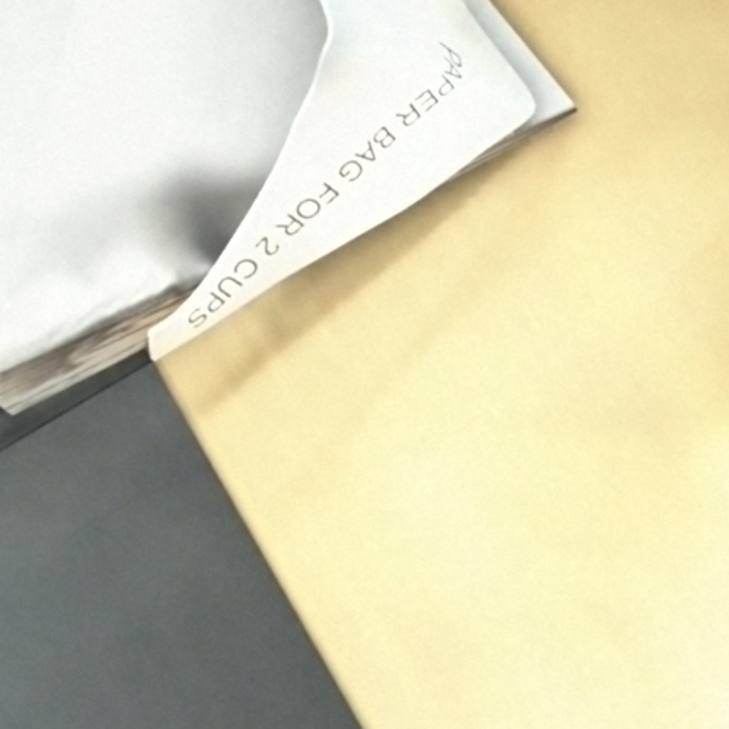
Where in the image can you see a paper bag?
(443,82)

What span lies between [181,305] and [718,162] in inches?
8.99

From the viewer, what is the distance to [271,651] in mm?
2686

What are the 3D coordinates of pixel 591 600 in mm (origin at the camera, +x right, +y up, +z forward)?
(91, -95, 1615)

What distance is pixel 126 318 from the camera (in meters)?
1.639

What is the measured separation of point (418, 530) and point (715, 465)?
12.4 centimetres

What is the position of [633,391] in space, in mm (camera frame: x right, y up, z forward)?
(109, -11, 1634)

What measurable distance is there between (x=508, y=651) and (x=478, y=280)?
157 mm

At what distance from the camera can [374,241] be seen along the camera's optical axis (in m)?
1.678

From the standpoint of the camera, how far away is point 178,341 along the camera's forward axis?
5.253 ft

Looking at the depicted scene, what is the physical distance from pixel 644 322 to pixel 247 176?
0.174 m

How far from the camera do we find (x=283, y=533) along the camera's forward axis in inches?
65.05

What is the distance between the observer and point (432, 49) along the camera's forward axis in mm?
1620

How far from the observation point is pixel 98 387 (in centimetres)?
276.7

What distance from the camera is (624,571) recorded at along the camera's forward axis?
161.5 cm
